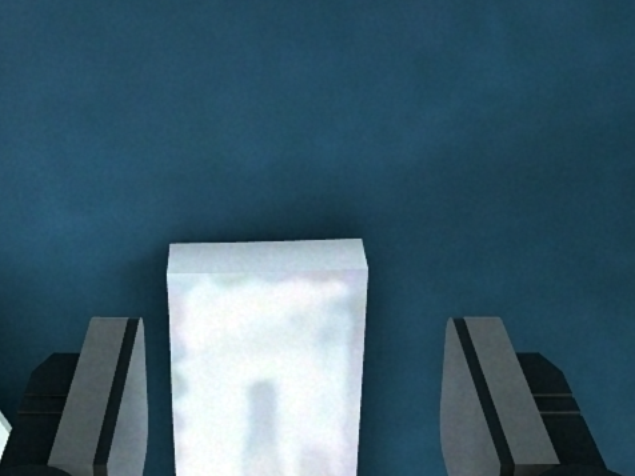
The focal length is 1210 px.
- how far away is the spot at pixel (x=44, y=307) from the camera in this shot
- 7.9 inches
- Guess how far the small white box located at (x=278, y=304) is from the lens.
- 7.4 inches
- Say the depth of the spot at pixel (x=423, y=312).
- 8.0 inches
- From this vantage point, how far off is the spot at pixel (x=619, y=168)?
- 7.6 inches
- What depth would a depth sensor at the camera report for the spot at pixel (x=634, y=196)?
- 7.7 inches
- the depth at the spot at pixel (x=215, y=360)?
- 7.6 inches
